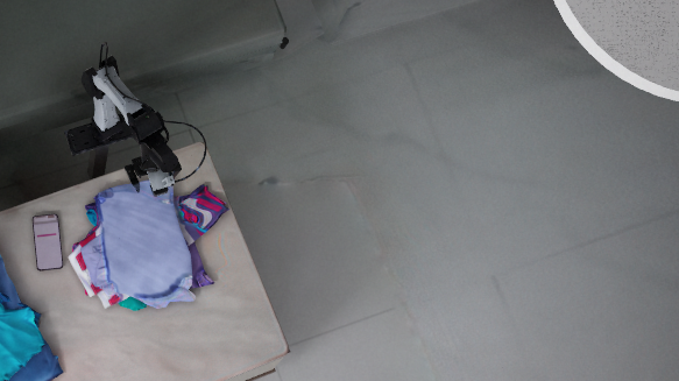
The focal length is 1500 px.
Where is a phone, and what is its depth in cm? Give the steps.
Position in the image: (42, 230)
Endpoints: (44, 214), (50, 270)
Span in the image = sqrt((50 - 44)^2 + (270 - 214)^2) = 56 px
Real span: about 16.8 cm
Depth = focal length * real span / span in the image = 1500 * 16.8 / 56 = 450.0 cm
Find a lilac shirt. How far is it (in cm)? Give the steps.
Position in the image: (111, 266)
Endpoints: (120, 185), (147, 305)
Span in the image = sqrt((147 - 120)^2 + (305 - 185)^2) = 123 px
Real span: about 36.8 cm
Depth = focal length * real span / span in the image = 1500 * 36.8 / 123 = 448.8 cm
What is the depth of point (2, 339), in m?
4.247
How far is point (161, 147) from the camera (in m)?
4.003
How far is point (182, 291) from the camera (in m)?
4.395
